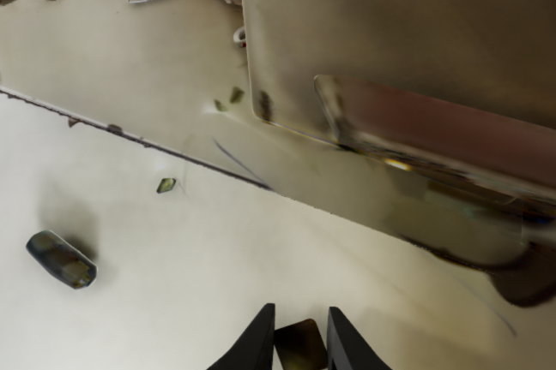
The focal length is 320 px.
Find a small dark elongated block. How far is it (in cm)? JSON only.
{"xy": [50, 252], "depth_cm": 12.7}
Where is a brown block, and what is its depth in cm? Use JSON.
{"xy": [300, 337], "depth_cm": 10.2}
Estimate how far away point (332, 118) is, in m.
0.099
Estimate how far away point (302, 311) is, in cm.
12.7
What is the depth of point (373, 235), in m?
0.142
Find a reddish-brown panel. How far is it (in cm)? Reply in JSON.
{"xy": [394, 116], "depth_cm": 9.7}
